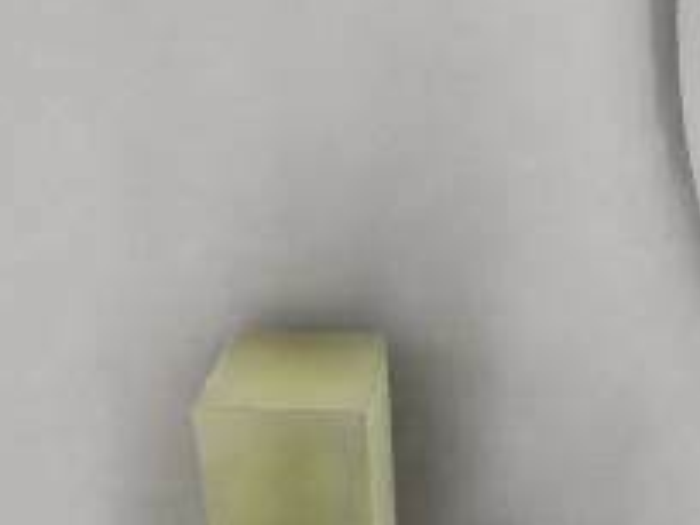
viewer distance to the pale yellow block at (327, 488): 11 centimeters
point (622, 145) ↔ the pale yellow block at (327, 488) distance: 5 centimeters
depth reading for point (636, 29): 10 centimeters
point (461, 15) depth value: 11 centimeters
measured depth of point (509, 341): 12 centimeters
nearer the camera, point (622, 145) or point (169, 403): point (622, 145)
